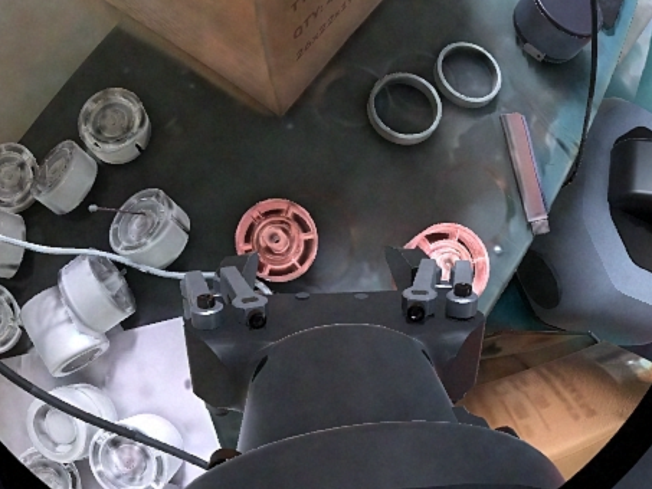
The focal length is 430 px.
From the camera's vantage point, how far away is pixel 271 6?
0.179 m

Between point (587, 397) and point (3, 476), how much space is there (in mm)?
576

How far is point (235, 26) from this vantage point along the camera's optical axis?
0.202m

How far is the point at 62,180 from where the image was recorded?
0.849 ft

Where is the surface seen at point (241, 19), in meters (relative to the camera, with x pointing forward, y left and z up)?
(0.189, 0.042, 0.112)

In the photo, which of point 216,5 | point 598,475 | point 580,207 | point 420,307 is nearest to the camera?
point 598,475

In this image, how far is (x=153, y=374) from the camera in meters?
0.277

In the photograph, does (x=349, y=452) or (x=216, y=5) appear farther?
(x=216, y=5)

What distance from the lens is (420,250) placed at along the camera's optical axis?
0.656 feet

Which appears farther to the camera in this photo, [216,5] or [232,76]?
[232,76]

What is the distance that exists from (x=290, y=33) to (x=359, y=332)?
0.191 m

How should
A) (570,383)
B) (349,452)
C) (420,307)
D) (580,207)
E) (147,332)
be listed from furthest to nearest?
(580,207)
(570,383)
(147,332)
(420,307)
(349,452)

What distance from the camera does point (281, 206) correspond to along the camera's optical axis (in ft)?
0.963

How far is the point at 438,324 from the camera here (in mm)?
122

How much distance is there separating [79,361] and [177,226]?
5.21 inches

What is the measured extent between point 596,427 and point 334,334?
46.8 cm

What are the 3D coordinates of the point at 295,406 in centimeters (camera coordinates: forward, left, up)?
(7.1, 0.5, -2.8)

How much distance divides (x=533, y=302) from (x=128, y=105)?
34.23 inches

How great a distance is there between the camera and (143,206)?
28.1 centimetres

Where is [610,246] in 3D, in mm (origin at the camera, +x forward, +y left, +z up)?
(663, -524, -16)

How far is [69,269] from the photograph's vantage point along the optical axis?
23.9 centimetres

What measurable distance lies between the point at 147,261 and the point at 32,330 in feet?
0.317

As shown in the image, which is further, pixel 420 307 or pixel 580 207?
pixel 580 207
